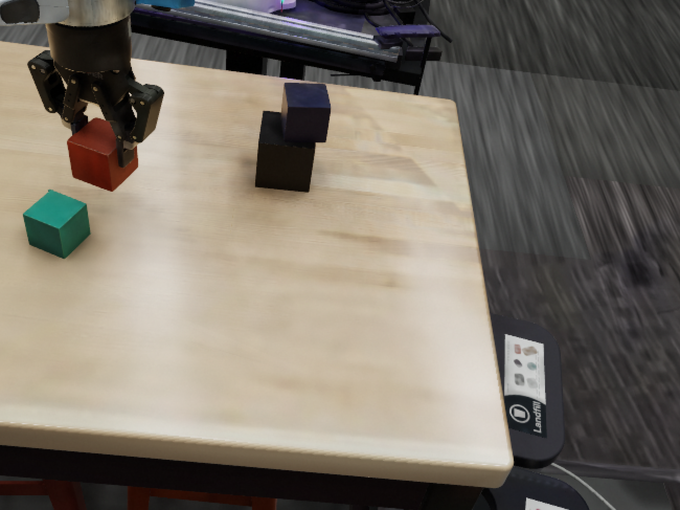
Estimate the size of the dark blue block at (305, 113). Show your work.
Real span: about 6.9 cm
Edges: (305, 82), (305, 142)
Span in pixels = 142 - 82 = 60 px
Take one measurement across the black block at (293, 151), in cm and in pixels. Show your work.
Real span: about 6.6 cm
Edges: (257, 148), (314, 154)
Span in pixels = sqrt((314 - 257)^2 + (154 - 148)^2) = 57 px
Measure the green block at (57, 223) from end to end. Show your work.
Real span: about 6.8 cm
Edges: (26, 211), (87, 236)
Span in pixels = sqrt((87 - 26)^2 + (236 - 211)^2) = 66 px
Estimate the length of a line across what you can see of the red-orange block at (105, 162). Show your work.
Real span: about 7.0 cm
Edges: (76, 133), (124, 181)
Span in pixels = sqrt((124 - 76)^2 + (181 - 133)^2) = 68 px
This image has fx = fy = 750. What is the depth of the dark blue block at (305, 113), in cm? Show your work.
Depth = focal length * real span / span in pixels = 750 * 6.9 / 60 = 86.2 cm
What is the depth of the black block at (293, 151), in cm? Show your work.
Depth = focal length * real span / span in pixels = 750 * 6.6 / 57 = 86.8 cm
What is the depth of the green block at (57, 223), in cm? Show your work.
Depth = focal length * real span / span in pixels = 750 * 6.8 / 66 = 77.3 cm
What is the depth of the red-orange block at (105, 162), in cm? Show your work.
Depth = focal length * real span / span in pixels = 750 * 7.0 / 68 = 77.2 cm
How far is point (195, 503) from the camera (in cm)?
162.7
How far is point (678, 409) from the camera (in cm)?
198.7
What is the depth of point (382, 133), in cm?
102.2
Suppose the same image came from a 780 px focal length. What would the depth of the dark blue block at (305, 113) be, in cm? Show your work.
Depth = focal length * real span / span in pixels = 780 * 6.9 / 60 = 89.7 cm
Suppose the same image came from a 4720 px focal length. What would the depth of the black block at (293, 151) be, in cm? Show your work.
Depth = focal length * real span / span in pixels = 4720 * 6.6 / 57 = 546.5 cm
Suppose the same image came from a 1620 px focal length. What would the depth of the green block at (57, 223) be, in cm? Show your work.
Depth = focal length * real span / span in pixels = 1620 * 6.8 / 66 = 166.9 cm
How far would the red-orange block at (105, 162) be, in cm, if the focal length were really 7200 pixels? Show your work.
Depth = focal length * real span / span in pixels = 7200 * 7.0 / 68 = 741.2 cm
